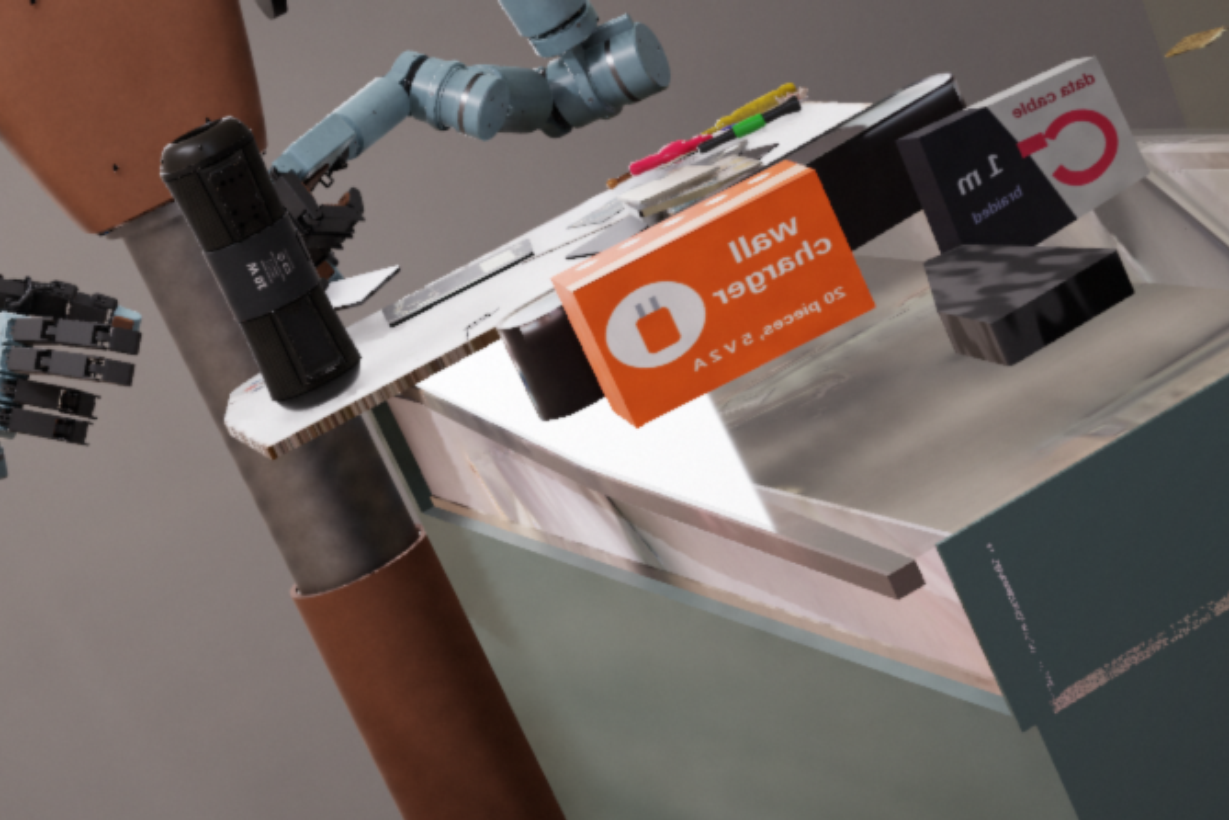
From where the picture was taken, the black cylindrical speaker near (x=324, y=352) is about 11 feet away.
